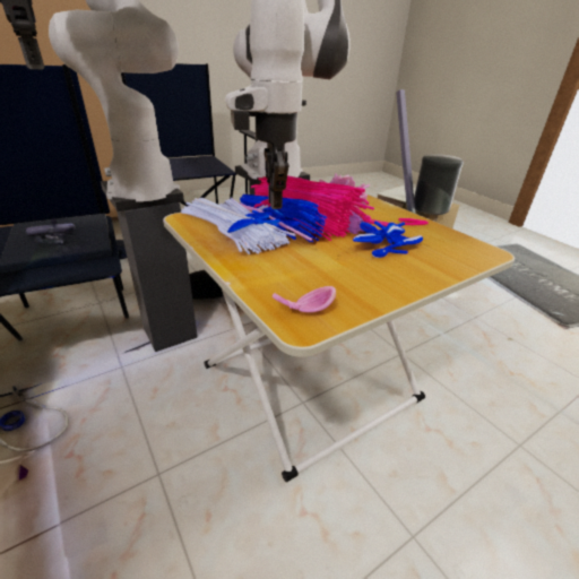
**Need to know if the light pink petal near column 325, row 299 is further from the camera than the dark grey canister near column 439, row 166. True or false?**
false

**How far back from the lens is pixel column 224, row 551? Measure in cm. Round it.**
69 centimeters

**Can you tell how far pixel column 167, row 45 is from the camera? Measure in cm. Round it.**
79 centimeters

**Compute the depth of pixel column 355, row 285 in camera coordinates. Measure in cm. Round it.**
64 centimeters

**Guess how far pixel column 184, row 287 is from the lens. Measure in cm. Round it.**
110 centimeters

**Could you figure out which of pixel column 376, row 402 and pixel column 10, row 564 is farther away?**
pixel column 376, row 402

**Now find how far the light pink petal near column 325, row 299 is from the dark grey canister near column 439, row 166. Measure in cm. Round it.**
119 centimeters

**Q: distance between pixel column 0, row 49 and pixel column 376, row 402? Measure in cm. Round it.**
196 centimeters

